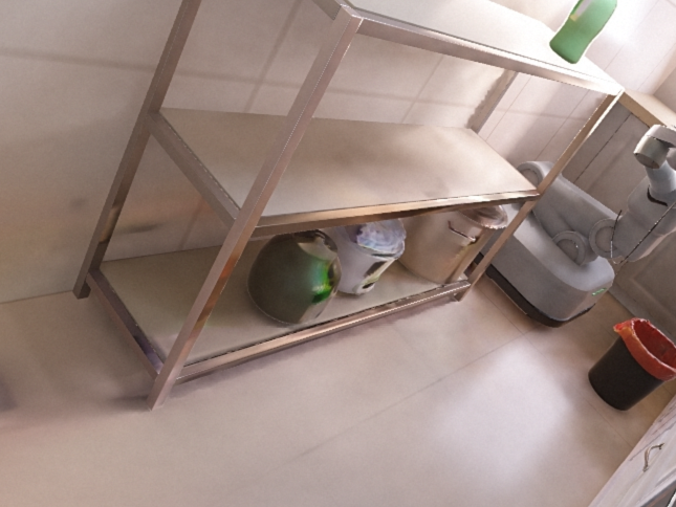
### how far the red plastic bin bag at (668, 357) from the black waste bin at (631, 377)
Approximately 0.21 m.

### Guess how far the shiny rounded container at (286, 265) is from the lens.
Depth: 1.59 m.

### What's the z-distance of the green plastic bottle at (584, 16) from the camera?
That's 1.58 m.

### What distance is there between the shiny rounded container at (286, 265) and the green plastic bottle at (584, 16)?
Close to 0.97 m.

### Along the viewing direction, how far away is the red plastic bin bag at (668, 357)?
I'd estimate 2.31 m.

